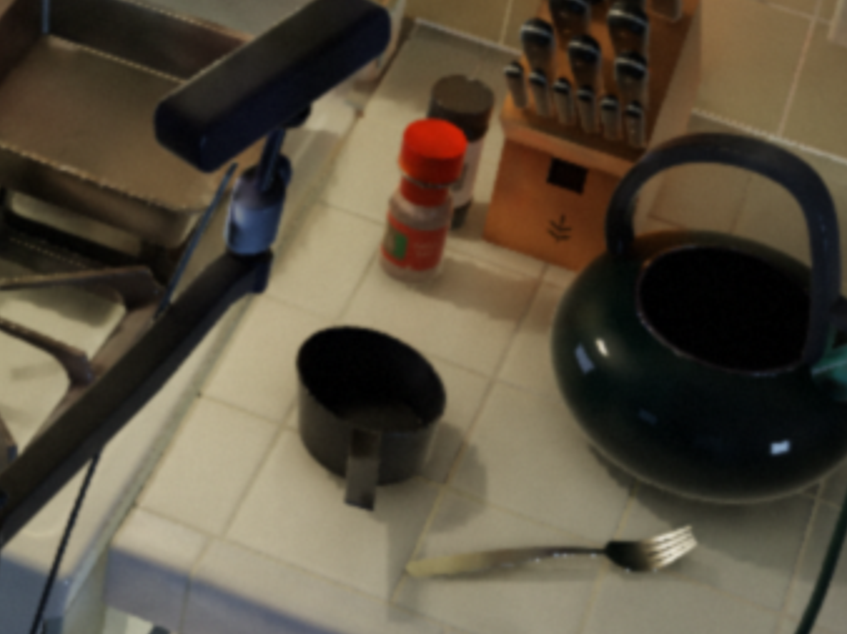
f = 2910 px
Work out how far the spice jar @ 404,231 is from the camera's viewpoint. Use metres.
It's roughly 1.97m from the lens.

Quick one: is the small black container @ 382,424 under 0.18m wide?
Yes

